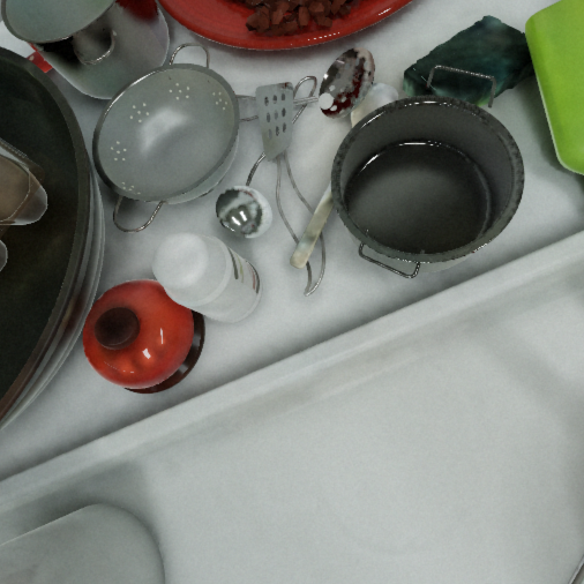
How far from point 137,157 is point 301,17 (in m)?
0.142

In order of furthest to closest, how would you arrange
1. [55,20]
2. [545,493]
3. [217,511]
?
[55,20] > [217,511] > [545,493]

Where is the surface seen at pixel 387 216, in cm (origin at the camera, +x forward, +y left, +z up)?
(23.5, -5.8, 4.6)

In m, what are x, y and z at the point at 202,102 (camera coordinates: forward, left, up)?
(0.261, 0.062, 0.131)

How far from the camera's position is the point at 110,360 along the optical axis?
0.712ft

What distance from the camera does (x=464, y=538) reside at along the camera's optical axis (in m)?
0.191

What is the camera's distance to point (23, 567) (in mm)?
158

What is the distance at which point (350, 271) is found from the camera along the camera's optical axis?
0.235 m

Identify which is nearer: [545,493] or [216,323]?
[545,493]

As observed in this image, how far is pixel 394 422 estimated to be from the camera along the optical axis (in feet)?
0.680

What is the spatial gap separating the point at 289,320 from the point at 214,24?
0.217m

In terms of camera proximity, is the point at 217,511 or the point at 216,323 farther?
the point at 216,323

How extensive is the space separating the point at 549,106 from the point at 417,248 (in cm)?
10.2

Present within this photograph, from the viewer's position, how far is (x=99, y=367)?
220mm

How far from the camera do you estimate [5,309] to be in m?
0.274

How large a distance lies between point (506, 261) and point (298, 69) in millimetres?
193

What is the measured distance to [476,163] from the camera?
22.9cm
